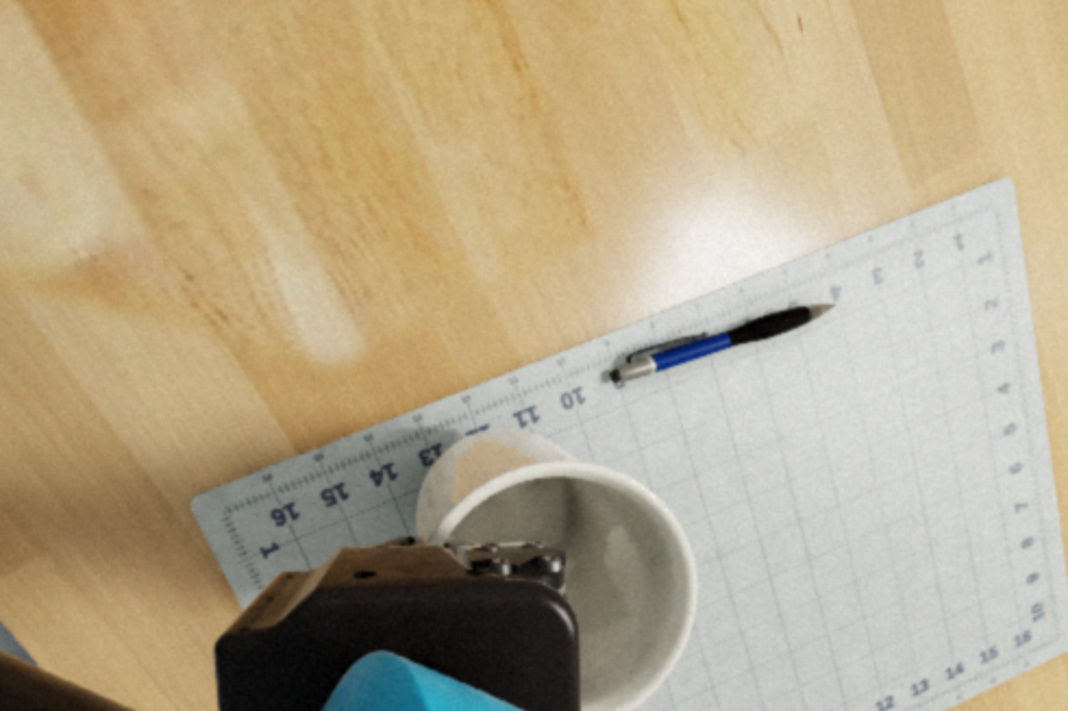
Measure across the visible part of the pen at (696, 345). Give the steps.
Physical size ≈ 12.2 cm
Edges: (609, 373), (832, 304)
Size in pixels = √((832 - 609)² + (373 - 304)²) = 233 px
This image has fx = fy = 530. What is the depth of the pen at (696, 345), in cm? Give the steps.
Distance = focal length · physical size / size in pixels = 530 · 12.2 / 233 = 27.8 cm
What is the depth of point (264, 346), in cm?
24.5
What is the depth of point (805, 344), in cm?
28.3
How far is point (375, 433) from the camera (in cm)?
25.7
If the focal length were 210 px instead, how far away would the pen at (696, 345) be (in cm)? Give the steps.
Distance = focal length · physical size / size in pixels = 210 · 12.2 / 233 = 11.0 cm
